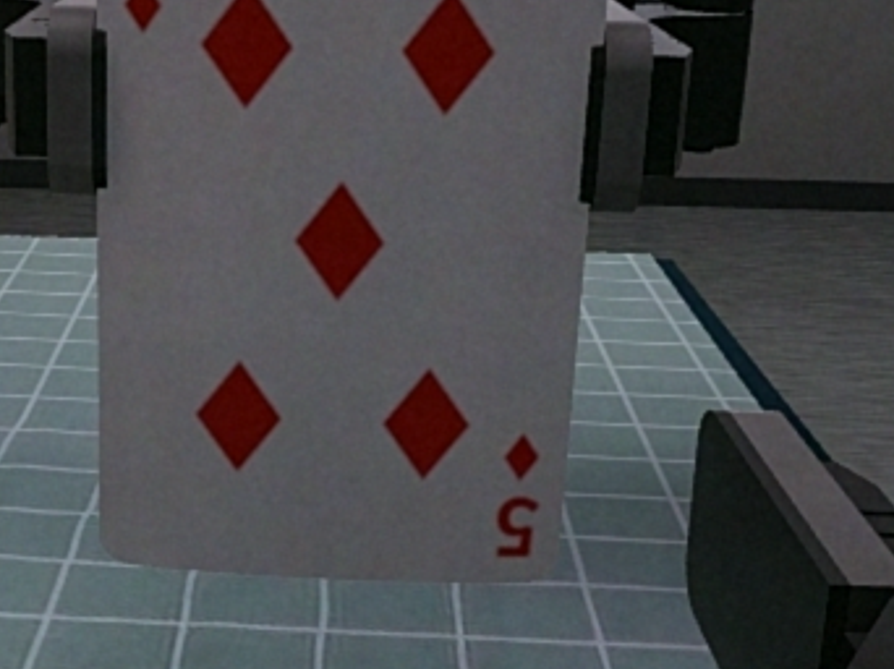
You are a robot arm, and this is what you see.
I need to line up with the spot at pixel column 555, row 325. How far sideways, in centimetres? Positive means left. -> -2.6
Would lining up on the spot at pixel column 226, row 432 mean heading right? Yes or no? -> no
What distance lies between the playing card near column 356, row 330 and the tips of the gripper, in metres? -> 0.021
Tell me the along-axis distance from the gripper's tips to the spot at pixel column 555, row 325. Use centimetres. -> 2.0
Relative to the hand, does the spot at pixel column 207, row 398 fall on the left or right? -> left
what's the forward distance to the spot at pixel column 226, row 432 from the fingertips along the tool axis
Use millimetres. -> 20
